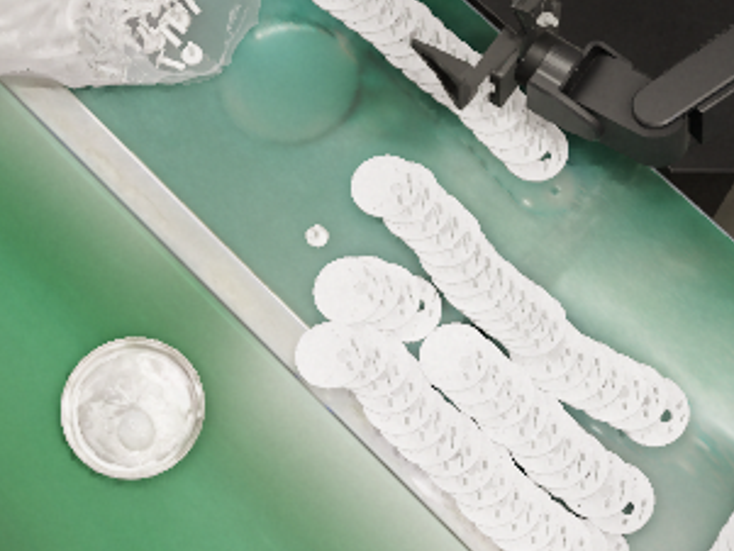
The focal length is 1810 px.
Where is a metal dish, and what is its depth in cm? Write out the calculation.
Pixel: (140, 410)
Edges: (100, 472), (165, 344)
Size in the image = sqrt((165 - 100)^2 + (472 - 344)^2) = 144 px
True size: about 13.2 cm
Depth = focal length * true size / size in the image = 1810 * 13.2 / 144 = 165.9 cm
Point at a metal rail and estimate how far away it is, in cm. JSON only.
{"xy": [57, 110], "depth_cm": 178.3}
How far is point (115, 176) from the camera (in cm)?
175.7
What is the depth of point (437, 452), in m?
1.631
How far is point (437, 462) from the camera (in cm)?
163.7
